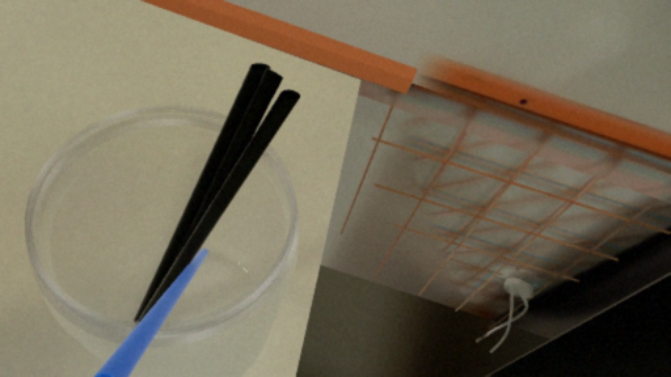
Which of the surface at [498, 132] or the black straw at pixel [218, 157] is the shorter distance from the camera? the black straw at pixel [218, 157]
What's the range from the camera to the blue straw at pixel [172, 295]? (in inches) 7.5 inches
Please compare the surface at [262, 152] and the surface at [385, 80] and say which is nearer to the camera. the surface at [262, 152]
At what distance from the camera does the surface at [146, 309] appear? (in inches) 12.0 inches
Depth estimate for the surface at [399, 94], please. (in inches) 22.1 inches
Give me the range from the camera to the surface at [222, 156]. (in inches) 9.1 inches
What is the distance between the camera and the surface at [228, 155]? (in inches) 9.0 inches
